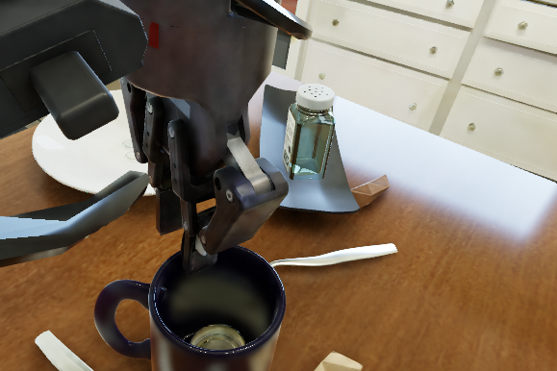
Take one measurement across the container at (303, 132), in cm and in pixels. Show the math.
Real size ≈ 5.3 cm
Opposite edges: (284, 139), (330, 146)
Apparent size = √((330 - 284)² + (146 - 139)²) = 47 px
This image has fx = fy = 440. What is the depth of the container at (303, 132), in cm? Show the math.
Depth = focal length × real size / apparent size = 440 × 5.3 / 47 = 49.6 cm
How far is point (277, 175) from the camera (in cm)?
19.6
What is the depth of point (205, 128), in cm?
19.6
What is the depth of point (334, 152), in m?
0.55
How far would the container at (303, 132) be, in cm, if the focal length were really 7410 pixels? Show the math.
Depth = focal length × real size / apparent size = 7410 × 5.3 / 47 = 835.6 cm
